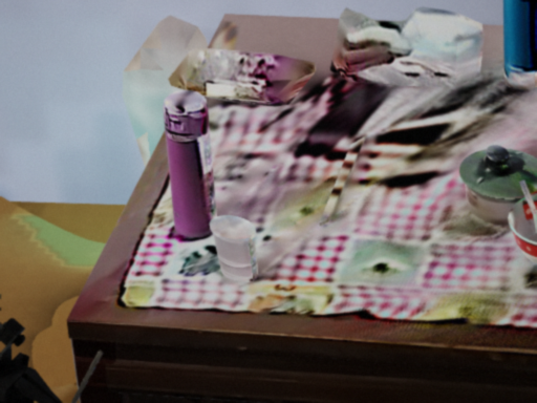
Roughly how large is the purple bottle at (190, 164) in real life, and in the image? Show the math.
Real span ≈ 23.1 cm
Edge pixels: (183, 90), (197, 236)
Span in the image = √((197 - 183)² + (236 - 90)²) = 147 px
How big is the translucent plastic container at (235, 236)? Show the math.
Real span ≈ 9.7 cm
Edge pixels: (232, 215), (235, 281)
Span in the image = √((235 - 232)² + (281 - 215)²) = 66 px
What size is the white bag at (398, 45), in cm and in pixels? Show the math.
Real span ≈ 24.8 cm
Edge pixels: (334, 43), (482, 48)
Span in the image = √((482 - 334)² + (48 - 43)²) = 148 px
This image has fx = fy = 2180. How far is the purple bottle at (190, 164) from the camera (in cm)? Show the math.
Depth = focal length · real span / span in the image = 2180 · 23.1 / 147 = 342.6 cm
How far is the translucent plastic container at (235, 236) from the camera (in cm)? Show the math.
Depth = focal length · real span / span in the image = 2180 · 9.7 / 66 = 320.4 cm
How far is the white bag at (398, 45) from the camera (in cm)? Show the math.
Depth = focal length · real span / span in the image = 2180 · 24.8 / 148 = 365.3 cm
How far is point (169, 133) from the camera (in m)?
3.219
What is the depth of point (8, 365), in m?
2.910
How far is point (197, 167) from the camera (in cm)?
323.7
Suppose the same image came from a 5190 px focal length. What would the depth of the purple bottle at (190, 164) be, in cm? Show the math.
Depth = focal length · real span / span in the image = 5190 · 23.1 / 147 = 815.6 cm
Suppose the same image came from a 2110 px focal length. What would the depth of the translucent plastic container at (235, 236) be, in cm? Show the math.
Depth = focal length · real span / span in the image = 2110 · 9.7 / 66 = 310.1 cm
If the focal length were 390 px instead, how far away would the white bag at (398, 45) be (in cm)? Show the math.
Depth = focal length · real span / span in the image = 390 · 24.8 / 148 = 65.4 cm
